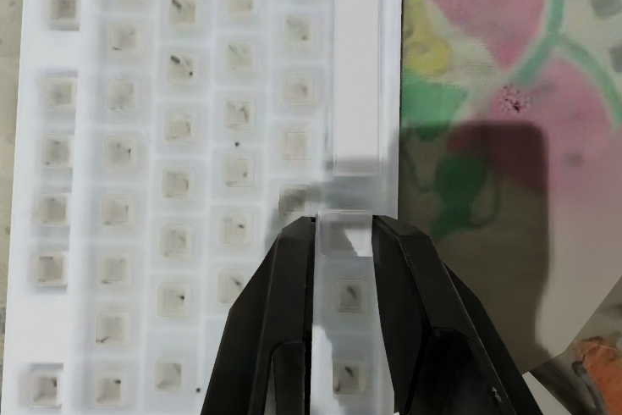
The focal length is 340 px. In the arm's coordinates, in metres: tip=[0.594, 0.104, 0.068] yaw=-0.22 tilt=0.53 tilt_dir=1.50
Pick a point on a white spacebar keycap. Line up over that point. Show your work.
White spacebar keycap: pixel (355, 152)
Spot straight below the gripper: (346, 220)
Offset right in the image ≈ 0.003 m
Offset up in the image ≈ 0.023 m
Image right, in the arm's axes = (cos(yaw), sin(yaw)) = (cos(-0.22), sin(-0.22)) = (0.976, -0.218)
Image up, in the arm's axes = (-sin(yaw), cos(yaw)) = (0.218, 0.976)
Move = offset right × image right + offset up × image up = 0.003 × (0.976, -0.218) + 0.023 × (0.218, 0.976) = (0.008, 0.022) m
Target = tip + move = (0.594, 0.104) + (0.008, 0.022) = (0.602, 0.126) m
Length of the move = √(0.008² + 0.022²) = 0.023 m
Lined up to begin with (within 0.02 m)? 0.023 ≥ 0.02, so no
